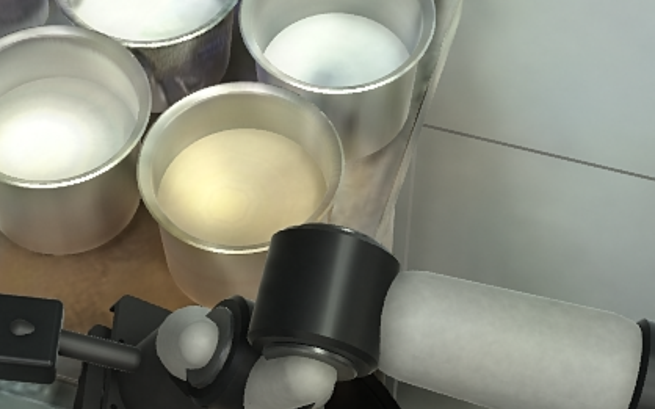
How far would I have to move to get from the point at x=215, y=94 to the metal seasoning tub at x=38, y=137 in a straight line? Reply in plain English. Answer: The vector from the point at x=215, y=94 to the metal seasoning tub at x=38, y=137 has a length of 0.12m.
How far back from the lens is the metal seasoning tub at x=38, y=137? Reply in plain English. Answer: Along the camera's viewing axis, the metal seasoning tub at x=38, y=137 is 1.28m out.
The point at x=649, y=137 or the point at x=254, y=137, which one's closer? Reply in plain English. Answer: When the point at x=254, y=137 and the point at x=649, y=137 are compared by distance to the camera, the closer is the point at x=254, y=137.
How much distance separates the camera from the point at x=516, y=188? Reply in plain English. Answer: From the lens, the point at x=516, y=188 is about 1.61m away.
Distance from camera: which is greater, the point at x=7, y=375 or the point at x=82, y=238? Reply in plain English. Answer: Depth comparison of the point at x=7, y=375 and the point at x=82, y=238: the farther is the point at x=82, y=238.
What distance separates the point at x=50, y=54 from the camera? Reply in plain English. Answer: The point at x=50, y=54 appears at a camera distance of 1.29m.
Estimate depth: the point at x=215, y=94. Reply in plain English. Answer: Seen from the camera, the point at x=215, y=94 lies at a depth of 1.26m.
